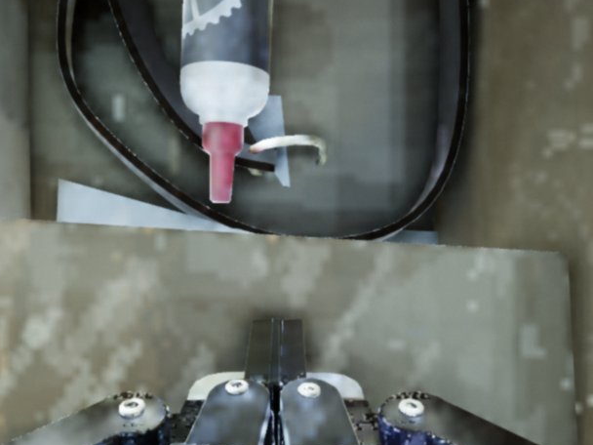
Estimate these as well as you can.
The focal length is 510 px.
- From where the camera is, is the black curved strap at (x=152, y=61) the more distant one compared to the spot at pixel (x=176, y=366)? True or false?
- true
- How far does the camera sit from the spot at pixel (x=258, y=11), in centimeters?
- 21.0 centimeters
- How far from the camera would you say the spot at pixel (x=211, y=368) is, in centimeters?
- 14.1 centimeters
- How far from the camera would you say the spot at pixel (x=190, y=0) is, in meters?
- 0.208 meters
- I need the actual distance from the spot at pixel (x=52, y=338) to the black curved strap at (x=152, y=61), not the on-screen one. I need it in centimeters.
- 13.8 centimeters
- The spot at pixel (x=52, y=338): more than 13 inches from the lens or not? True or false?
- false
